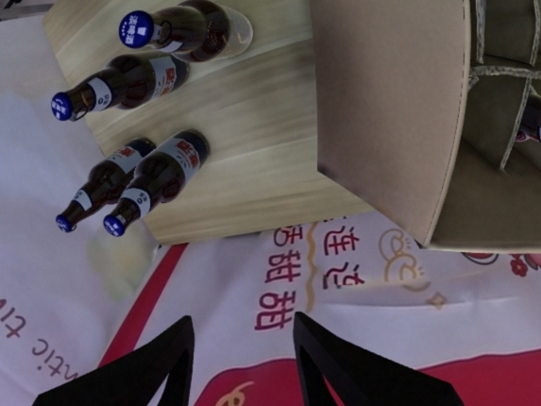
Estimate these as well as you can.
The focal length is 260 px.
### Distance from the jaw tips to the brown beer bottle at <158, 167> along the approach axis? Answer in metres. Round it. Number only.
0.23

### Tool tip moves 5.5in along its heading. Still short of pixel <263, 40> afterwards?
yep

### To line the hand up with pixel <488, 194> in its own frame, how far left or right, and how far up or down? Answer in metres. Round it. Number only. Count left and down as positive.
[-0.19, -0.05]

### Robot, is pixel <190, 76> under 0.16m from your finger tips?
nope

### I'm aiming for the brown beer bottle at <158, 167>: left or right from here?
left

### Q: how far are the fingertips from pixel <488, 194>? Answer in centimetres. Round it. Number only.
21

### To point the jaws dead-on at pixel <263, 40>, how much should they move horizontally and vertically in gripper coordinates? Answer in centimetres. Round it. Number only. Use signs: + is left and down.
[-3, -22]

